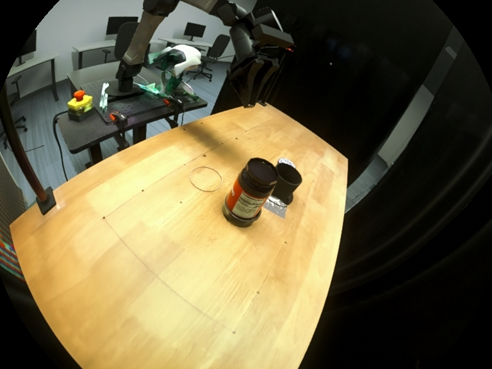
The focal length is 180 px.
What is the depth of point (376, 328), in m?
0.307
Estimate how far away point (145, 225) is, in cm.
29.2
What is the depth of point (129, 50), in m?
0.396
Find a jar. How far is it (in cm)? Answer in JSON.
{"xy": [252, 186], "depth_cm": 29.7}
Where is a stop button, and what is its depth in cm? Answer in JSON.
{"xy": [78, 113], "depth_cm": 36.9}
